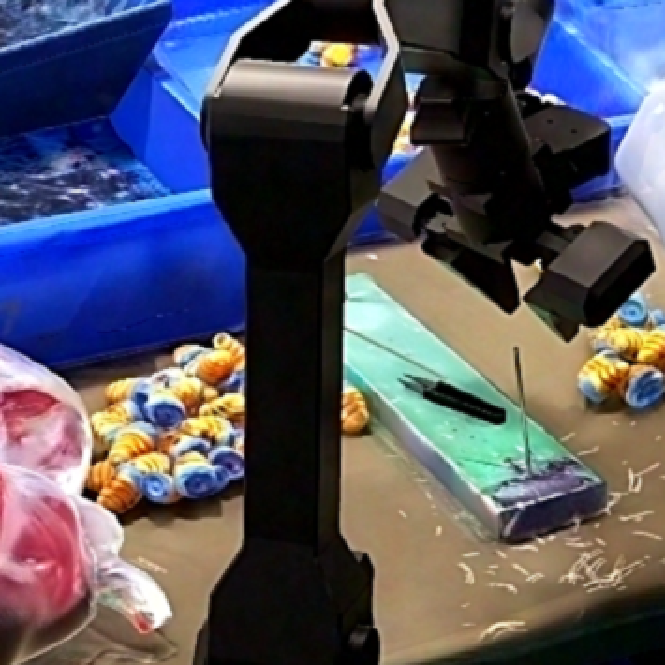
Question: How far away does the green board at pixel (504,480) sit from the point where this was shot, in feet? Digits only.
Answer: 4.6

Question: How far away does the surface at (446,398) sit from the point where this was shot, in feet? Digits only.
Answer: 4.9

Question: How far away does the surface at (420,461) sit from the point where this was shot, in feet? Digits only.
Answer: 4.8

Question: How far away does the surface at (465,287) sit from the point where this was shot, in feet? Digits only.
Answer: 5.5

